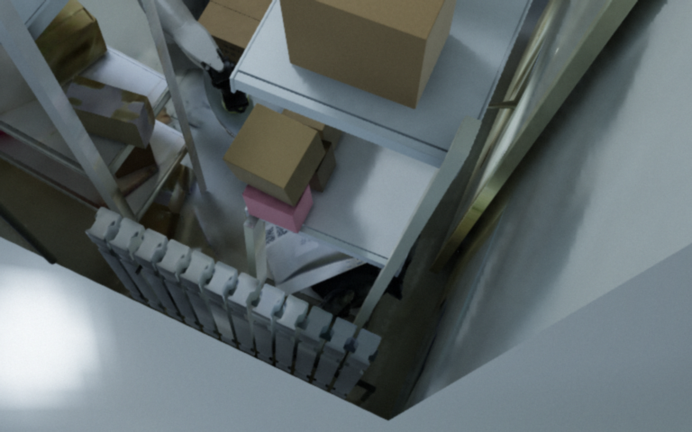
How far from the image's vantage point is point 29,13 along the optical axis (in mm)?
1371

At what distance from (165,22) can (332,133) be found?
703 mm

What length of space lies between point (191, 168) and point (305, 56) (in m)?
1.750

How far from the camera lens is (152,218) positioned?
2666 millimetres

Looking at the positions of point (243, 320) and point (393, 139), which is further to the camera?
point (243, 320)

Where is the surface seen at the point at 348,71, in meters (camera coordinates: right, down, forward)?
(0.004, -0.228, 1.119)

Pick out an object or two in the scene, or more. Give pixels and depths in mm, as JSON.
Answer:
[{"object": "pink box", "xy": [263, 208], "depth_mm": 1631}, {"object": "white radiator", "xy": [164, 263], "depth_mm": 1856}]

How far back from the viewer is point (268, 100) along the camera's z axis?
118.4 cm

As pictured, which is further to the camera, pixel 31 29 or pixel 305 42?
pixel 31 29

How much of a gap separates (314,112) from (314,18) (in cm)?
18.0

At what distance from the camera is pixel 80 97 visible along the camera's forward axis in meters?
1.880

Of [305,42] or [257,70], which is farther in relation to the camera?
[257,70]

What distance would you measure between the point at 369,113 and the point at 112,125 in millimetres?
1017

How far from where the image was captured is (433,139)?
3.698ft

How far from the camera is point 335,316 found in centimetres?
217.4

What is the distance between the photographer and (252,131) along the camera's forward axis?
151.2cm

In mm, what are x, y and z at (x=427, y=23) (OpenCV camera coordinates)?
(110, -260, 962)

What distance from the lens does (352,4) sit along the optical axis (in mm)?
974
